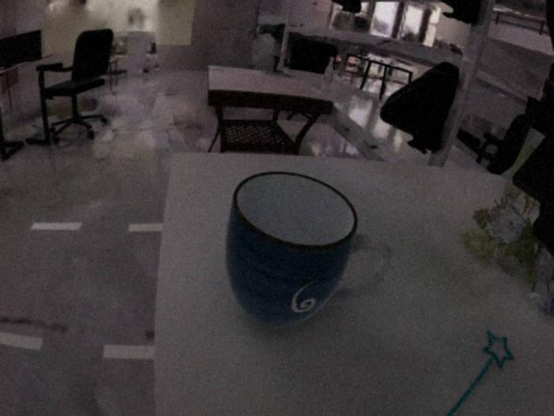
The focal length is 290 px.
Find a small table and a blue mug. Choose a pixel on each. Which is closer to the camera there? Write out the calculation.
Small table: at (304, 94), depth ≈ 135.1 cm
Blue mug: at (280, 217), depth ≈ 22.4 cm
Depths: 22.4 < 135.1
Closer: blue mug
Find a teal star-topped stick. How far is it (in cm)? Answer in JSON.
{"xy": [502, 339], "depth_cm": 19.8}
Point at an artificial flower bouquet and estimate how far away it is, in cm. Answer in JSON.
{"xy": [525, 238], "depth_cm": 29.5}
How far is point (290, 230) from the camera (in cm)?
23.0
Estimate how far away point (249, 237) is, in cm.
15.1
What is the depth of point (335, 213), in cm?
20.0
